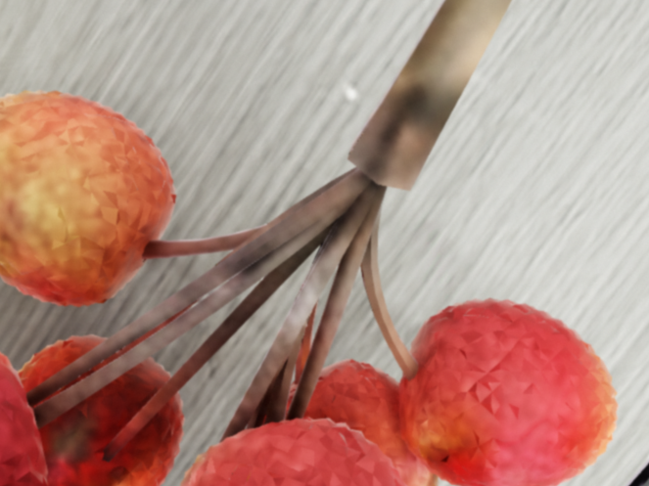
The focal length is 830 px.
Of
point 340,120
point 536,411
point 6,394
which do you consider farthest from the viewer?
point 340,120

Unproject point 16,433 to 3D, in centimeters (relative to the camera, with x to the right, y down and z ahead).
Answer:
(-4.1, 2.5, 10.8)

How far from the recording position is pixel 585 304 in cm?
22.5

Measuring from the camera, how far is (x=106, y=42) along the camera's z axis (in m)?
0.209

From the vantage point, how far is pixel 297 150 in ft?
0.706

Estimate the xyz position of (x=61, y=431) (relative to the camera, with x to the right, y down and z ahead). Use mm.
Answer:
(-48, 34, 148)

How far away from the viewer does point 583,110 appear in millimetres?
218

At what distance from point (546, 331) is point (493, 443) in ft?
0.074

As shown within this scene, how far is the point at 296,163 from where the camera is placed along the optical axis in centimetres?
21.6

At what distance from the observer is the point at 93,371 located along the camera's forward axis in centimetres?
15.3

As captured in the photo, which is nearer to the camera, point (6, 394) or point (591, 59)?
point (6, 394)

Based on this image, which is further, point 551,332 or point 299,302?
point 551,332

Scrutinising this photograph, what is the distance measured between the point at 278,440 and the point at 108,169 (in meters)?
0.056

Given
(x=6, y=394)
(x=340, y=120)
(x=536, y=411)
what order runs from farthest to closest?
(x=340, y=120) → (x=536, y=411) → (x=6, y=394)

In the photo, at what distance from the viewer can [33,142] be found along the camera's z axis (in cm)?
13.8

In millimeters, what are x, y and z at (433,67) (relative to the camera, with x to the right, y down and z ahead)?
(12, -19, 94)

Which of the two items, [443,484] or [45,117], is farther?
[443,484]

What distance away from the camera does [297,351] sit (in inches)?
4.83

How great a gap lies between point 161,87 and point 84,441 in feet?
0.321

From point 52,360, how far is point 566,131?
139 millimetres

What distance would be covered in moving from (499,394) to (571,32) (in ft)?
0.368

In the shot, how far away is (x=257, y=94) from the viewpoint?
21.3cm

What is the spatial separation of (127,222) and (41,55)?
8.7cm
